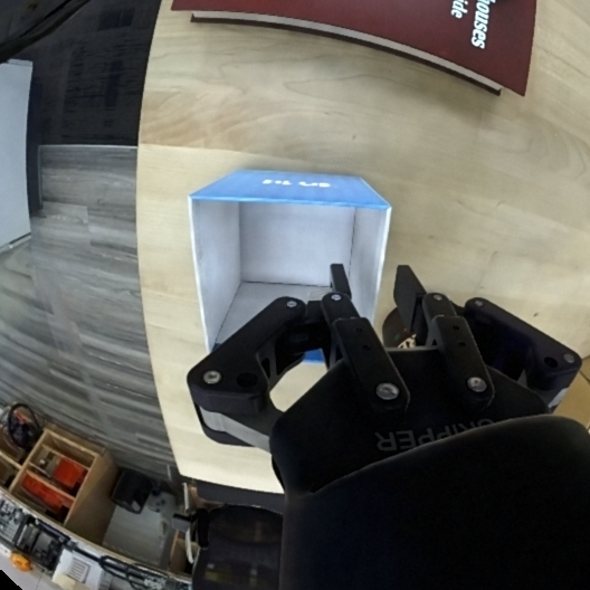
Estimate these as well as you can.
[INFO] depth at the point at 215,468: 0.41 metres
[INFO] dist the point at 228,192 to the point at 400,153: 0.13 metres
[INFO] range to the point at 314,0: 0.12 metres
